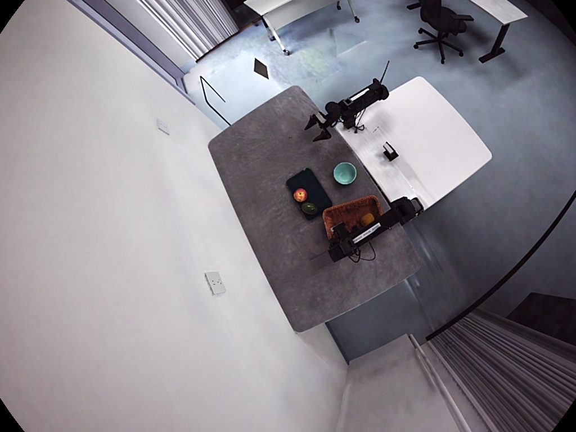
Prompt: Report the point-to-point distance between the teal bowl at (347, 174) and pixel (175, 409). In cm, please. Leave out the unit.
Response: 124.0

Prompt: Report the depth value at the teal bowl at (347, 174). In cm, please. Leave out the unit.
Response: 123.6

Prompt: Pixel (292, 340) is it farther from camera than pixel (302, 175)?
Response: No

Prompt: Which of pixel (335, 333) or pixel (73, 272) is the shorter distance from the camera?
Response: pixel (73, 272)

Prompt: How far do you reckon pixel (292, 340) is from pixel (302, 175), in cm? Leave out the unit.
Response: 90.0

Prompt: Determine whether pixel (175, 409) is positioned farther from the camera than pixel (443, 168).
Response: No

Prompt: Distance of pixel (112, 263) from the lens, in cm? Leave out the unit.
Response: 45.6

